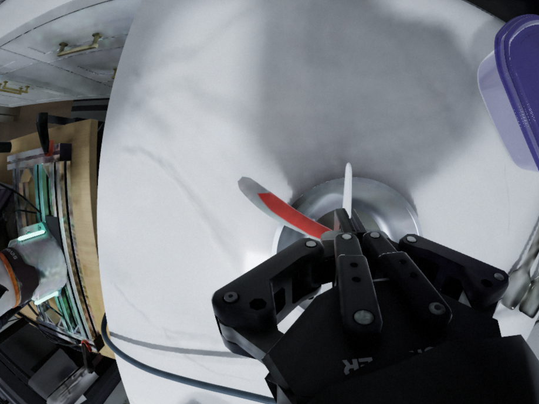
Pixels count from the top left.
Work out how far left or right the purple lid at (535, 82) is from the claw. Right: 0.195 metres
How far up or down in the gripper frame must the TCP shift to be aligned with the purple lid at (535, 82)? Up: 0.127 metres
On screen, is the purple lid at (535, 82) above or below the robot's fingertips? Above
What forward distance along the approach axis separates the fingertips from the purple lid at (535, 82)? Around 0.025 metres
